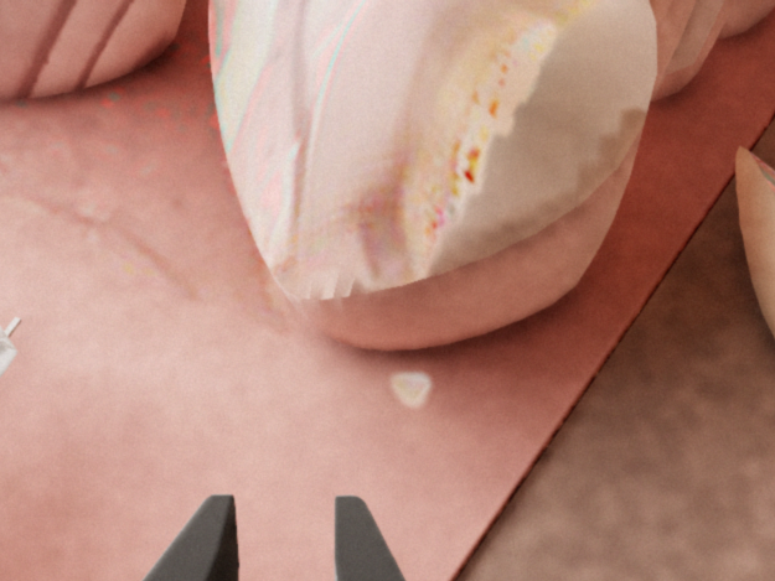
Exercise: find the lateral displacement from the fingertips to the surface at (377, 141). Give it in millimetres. 17 mm to the right, approximately.
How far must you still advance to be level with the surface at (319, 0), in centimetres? 26.1 cm more.
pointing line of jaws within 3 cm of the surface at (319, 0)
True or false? true
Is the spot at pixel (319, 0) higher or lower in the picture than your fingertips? In the picture, the spot at pixel (319, 0) appears higher than the fingertips.
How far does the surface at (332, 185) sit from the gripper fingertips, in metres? Around 0.205 m, I'd say.
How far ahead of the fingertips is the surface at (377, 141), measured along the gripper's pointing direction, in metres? About 0.184 m, forward only.
